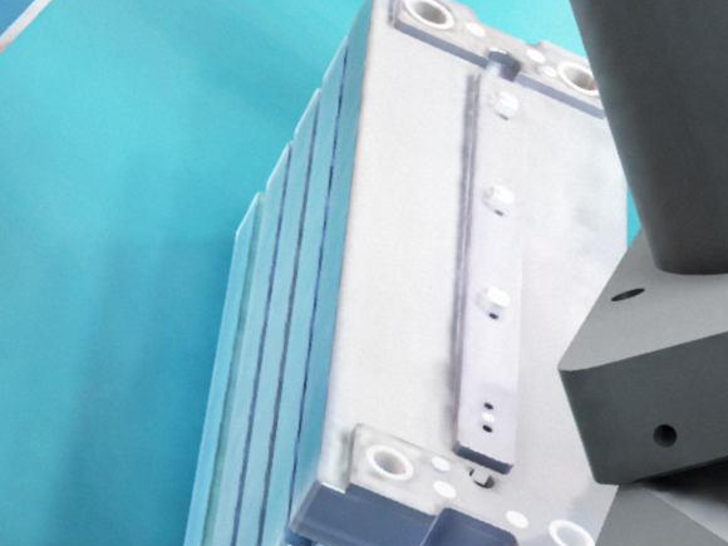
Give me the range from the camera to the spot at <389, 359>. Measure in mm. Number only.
648

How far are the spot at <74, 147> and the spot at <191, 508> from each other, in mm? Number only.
109

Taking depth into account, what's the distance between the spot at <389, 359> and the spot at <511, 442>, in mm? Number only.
25

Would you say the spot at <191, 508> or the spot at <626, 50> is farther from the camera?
spot at <191, 508>

